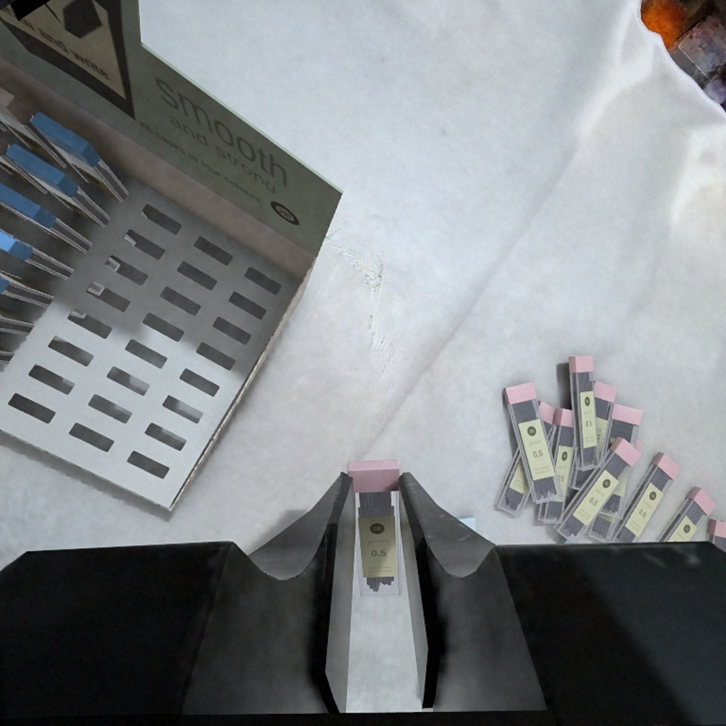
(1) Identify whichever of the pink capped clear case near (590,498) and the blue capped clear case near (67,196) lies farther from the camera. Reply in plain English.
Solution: Probably the pink capped clear case.
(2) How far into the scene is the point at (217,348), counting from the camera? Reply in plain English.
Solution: Maybe 7.3 inches.
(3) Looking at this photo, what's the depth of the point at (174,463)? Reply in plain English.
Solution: 7.0 inches.
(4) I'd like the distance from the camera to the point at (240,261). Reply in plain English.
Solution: Approximately 7.4 inches.
